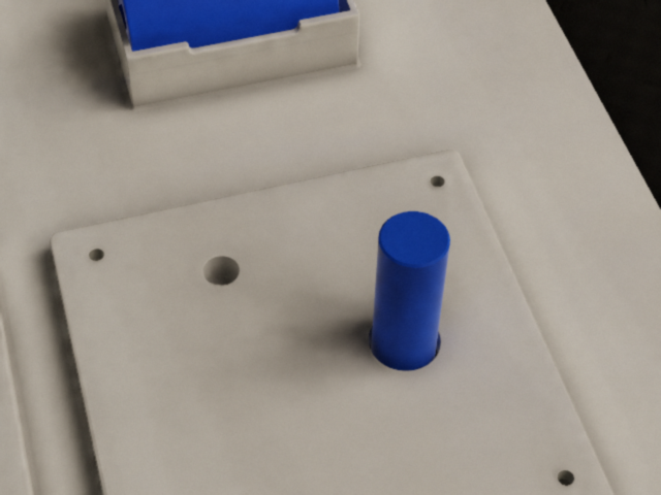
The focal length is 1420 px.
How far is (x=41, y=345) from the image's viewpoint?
1.145ft

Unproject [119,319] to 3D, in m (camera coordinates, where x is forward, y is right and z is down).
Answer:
(0.344, -0.051, 0.017)

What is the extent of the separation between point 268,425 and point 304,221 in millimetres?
61

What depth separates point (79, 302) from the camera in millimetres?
347

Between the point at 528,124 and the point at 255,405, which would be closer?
the point at 255,405

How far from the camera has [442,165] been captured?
0.376 m

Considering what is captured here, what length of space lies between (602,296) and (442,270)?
6.6 cm

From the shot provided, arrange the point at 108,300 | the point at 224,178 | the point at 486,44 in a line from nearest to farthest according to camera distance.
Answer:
the point at 108,300
the point at 224,178
the point at 486,44

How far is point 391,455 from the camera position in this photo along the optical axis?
32.3 cm

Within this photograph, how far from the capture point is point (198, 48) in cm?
38.8

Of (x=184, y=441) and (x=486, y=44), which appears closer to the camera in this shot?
(x=184, y=441)

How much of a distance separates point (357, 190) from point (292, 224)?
0.067 ft

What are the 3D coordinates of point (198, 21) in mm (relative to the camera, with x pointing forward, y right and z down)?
(385, -36, -61)

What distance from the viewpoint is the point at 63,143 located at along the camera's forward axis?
1.277ft

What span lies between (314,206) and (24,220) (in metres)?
0.077

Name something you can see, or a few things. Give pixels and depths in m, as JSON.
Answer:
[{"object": "blue peg", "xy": [418, 237], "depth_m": 0.310}]

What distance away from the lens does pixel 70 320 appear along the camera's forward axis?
344 millimetres

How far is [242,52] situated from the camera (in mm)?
392
